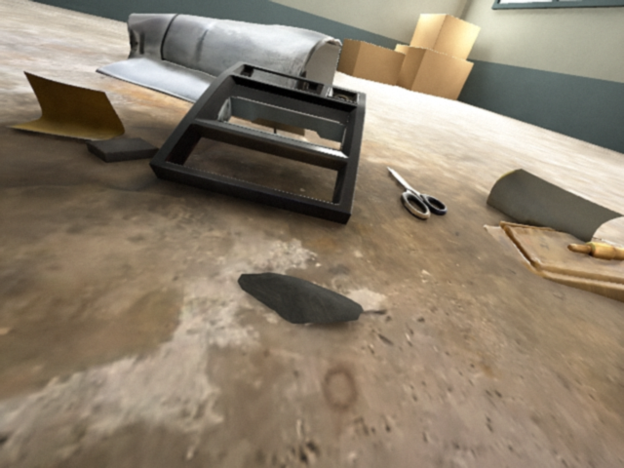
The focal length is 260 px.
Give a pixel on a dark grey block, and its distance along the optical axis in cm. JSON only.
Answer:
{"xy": [135, 149], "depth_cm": 32.7}

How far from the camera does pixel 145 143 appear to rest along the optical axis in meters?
0.35

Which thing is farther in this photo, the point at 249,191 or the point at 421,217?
the point at 421,217

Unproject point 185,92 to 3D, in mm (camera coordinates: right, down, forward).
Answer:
(-302, -340, 622)

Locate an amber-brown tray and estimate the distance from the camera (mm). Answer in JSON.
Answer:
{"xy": [564, 252], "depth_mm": 342}

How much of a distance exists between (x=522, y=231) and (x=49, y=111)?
69.9cm

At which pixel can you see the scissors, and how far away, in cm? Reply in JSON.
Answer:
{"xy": [415, 214], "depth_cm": 36.0}

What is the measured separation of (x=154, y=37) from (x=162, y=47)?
0.101 ft

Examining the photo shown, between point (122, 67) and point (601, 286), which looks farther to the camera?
point (122, 67)

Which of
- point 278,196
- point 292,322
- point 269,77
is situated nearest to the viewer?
point 292,322

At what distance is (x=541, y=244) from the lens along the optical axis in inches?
13.93

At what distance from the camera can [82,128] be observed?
37.1 cm

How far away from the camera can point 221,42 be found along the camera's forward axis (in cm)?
64.7

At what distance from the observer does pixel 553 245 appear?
1.158 ft

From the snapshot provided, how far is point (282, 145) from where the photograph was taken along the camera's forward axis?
12.88 inches

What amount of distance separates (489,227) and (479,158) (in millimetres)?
494

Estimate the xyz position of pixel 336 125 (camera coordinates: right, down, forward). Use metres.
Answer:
(0.038, -0.167, 0.398)

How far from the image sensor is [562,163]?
3.308 ft

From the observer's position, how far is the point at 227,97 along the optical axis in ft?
1.28

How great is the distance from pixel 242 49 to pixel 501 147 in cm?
98.8
